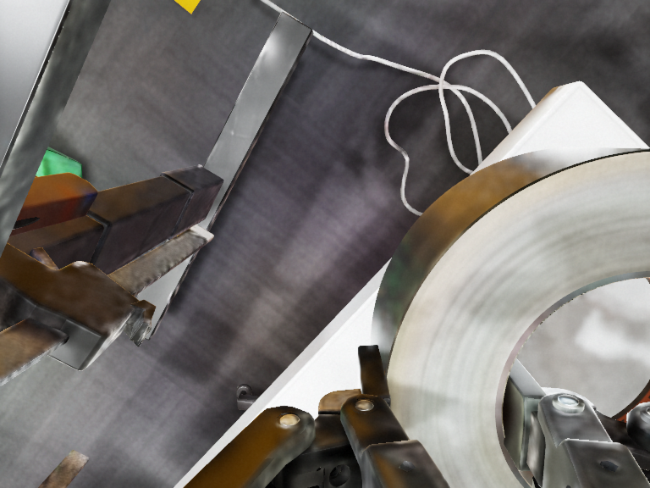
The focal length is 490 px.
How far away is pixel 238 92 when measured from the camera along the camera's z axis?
0.900m

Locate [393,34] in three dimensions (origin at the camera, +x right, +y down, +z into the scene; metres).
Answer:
(0.122, -0.369, 0.864)

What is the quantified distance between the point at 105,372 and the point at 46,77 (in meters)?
1.040

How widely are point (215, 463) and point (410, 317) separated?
0.063 meters

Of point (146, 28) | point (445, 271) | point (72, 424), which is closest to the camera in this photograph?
point (445, 271)

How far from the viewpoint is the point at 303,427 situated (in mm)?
111

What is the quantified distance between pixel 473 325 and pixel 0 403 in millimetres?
1236

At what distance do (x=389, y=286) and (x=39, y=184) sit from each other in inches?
8.17

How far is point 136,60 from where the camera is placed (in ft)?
2.948

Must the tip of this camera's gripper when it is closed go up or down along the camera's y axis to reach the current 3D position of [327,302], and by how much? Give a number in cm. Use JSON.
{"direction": "down", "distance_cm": 7.4}

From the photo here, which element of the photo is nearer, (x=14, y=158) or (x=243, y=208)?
(x=14, y=158)

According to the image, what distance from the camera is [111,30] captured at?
890 millimetres

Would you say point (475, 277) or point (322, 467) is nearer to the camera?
point (322, 467)

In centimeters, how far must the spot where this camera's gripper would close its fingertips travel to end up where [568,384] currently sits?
9.3

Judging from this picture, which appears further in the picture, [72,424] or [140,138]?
[72,424]

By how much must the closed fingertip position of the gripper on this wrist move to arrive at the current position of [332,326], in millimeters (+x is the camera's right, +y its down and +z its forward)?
(-32, -3, 69)

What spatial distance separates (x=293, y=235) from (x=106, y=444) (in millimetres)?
629

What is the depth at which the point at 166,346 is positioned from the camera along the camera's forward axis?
1015mm

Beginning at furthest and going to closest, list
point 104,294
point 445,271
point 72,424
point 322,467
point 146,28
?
point 72,424, point 146,28, point 104,294, point 445,271, point 322,467

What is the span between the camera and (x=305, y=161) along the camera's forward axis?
91.9 centimetres

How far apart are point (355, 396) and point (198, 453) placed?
1066 mm

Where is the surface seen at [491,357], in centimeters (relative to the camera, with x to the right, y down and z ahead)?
(4.7, 3.2, 13.7)

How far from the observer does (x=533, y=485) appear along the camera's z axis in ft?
0.408

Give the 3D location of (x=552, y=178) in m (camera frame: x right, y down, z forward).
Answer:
(0.059, -0.017, 0.127)

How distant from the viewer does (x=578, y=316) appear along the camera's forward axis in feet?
0.698

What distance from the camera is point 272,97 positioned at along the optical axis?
2.663 feet

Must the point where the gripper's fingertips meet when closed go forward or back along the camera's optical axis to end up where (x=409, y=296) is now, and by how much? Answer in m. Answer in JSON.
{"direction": "back", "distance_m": 0.029}
